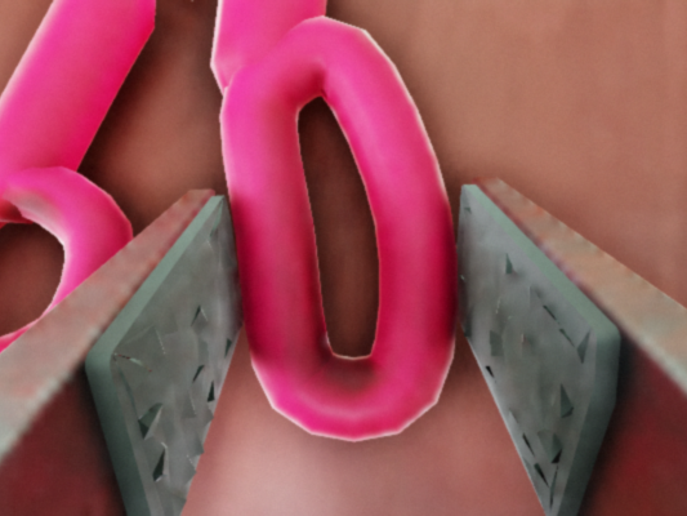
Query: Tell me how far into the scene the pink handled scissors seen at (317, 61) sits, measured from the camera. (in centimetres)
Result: Approx. 7.7 centimetres.
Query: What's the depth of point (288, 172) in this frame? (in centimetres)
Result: Approx. 7.4 centimetres.
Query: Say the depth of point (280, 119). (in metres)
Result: Approx. 0.076 metres.
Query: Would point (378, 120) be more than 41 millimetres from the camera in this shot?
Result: Yes.
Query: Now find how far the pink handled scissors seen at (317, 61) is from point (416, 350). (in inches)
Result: Approx. 2.0 inches.
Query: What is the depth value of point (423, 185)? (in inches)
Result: Approx. 2.9 inches.
